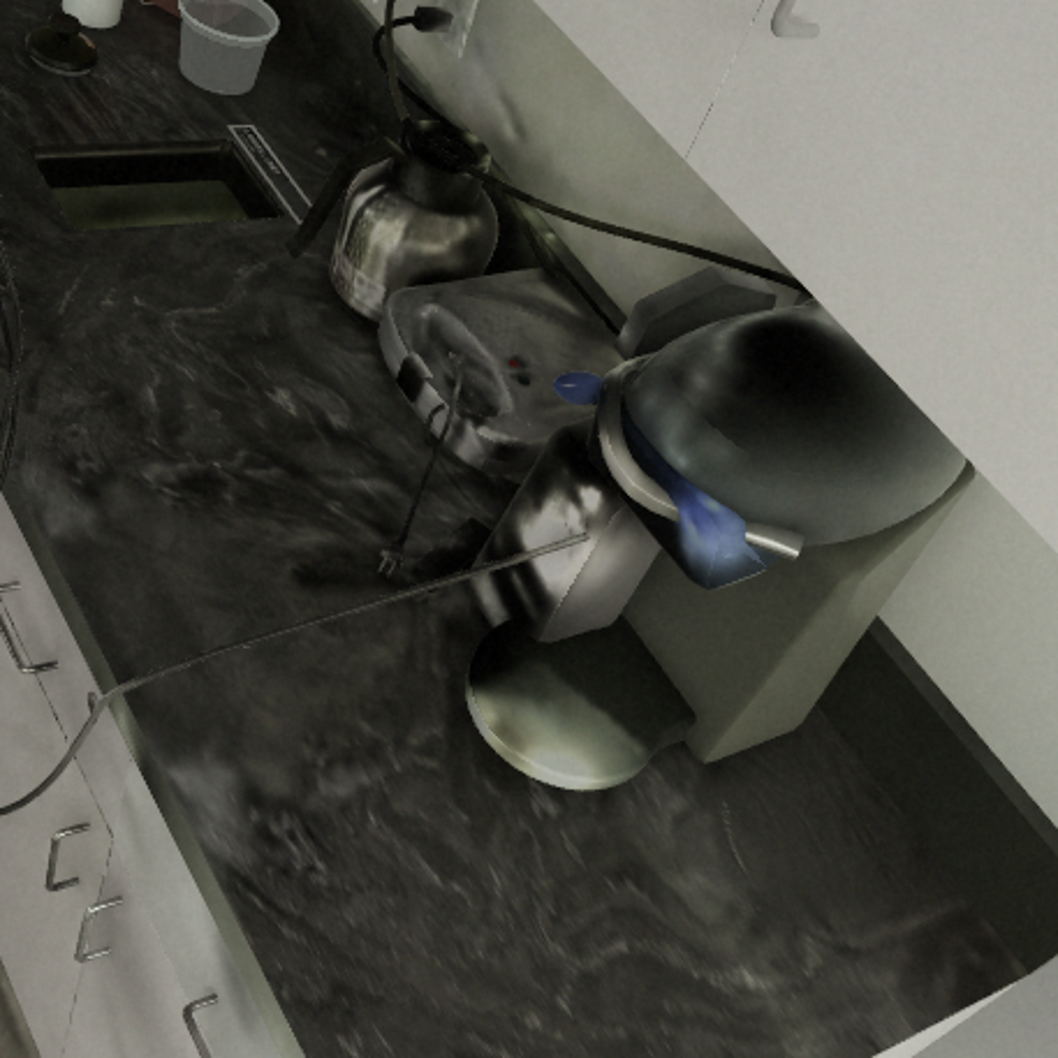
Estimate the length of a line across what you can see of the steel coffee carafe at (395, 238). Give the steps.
Physical size ≈ 17.0 cm
Edges: (347, 308), (444, 169)
Apparent size = sqrt((444 - 347)^2 + (308 - 169)^2) = 169 px
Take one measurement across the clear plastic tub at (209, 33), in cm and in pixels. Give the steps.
Physical size ≈ 10.5 cm
Edges: (180, 39), (270, 39)
Apparent size = 270 - 180 = 90 px
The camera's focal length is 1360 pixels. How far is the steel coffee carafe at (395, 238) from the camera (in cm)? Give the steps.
Distance from the camera = focal length * physical size / apparent size = 1360 * 17.0 / 169 = 136.8 cm
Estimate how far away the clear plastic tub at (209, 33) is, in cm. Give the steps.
Distance from the camera = focal length * physical size / apparent size = 1360 * 10.5 / 90 = 158.7 cm
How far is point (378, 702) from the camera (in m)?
1.106
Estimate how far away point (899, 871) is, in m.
1.152
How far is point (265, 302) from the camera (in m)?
1.382
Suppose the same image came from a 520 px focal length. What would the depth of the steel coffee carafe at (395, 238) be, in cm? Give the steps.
Distance from the camera = focal length * physical size / apparent size = 520 * 17.0 / 169 = 52.3 cm
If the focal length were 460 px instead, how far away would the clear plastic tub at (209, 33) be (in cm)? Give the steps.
Distance from the camera = focal length * physical size / apparent size = 460 * 10.5 / 90 = 53.7 cm
